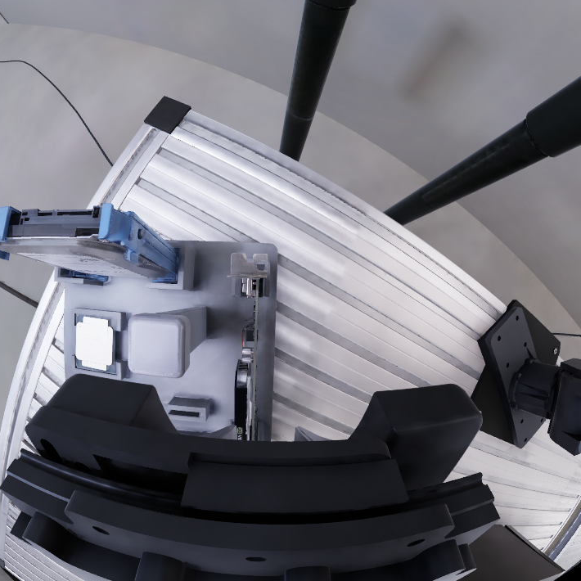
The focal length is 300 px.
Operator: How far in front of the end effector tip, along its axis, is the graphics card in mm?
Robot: ~40 millimetres
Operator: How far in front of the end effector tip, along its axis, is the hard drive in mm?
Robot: ~13 millimetres
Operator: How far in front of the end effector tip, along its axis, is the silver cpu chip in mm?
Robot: ~97 millimetres
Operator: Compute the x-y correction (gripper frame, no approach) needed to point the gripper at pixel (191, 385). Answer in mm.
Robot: 72 millimetres left, then 59 millimetres down
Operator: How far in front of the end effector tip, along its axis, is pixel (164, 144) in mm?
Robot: ~208 millimetres
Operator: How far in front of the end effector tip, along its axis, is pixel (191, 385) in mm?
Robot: ~102 millimetres
